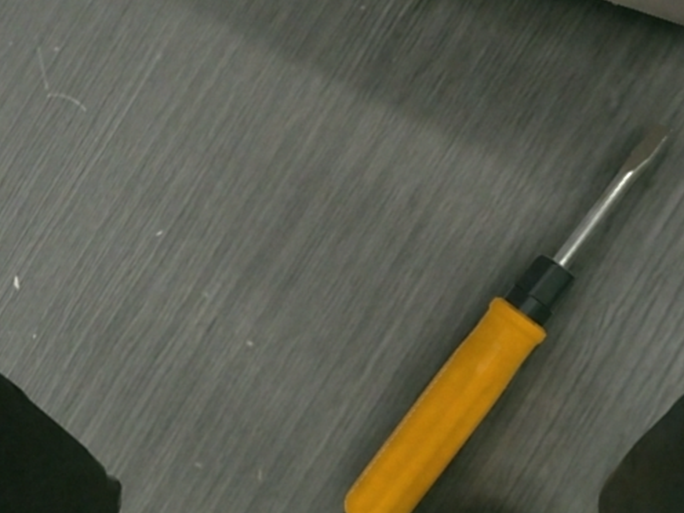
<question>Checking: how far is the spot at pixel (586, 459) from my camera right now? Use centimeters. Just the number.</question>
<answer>17</answer>
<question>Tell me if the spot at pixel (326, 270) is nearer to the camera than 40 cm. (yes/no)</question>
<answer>yes</answer>
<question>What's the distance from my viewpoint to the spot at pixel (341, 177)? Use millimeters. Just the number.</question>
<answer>231</answer>
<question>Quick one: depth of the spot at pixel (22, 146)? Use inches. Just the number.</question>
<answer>12</answer>
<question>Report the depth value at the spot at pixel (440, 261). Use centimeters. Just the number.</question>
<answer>21</answer>
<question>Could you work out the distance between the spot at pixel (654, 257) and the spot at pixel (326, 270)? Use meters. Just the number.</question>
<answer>0.10</answer>
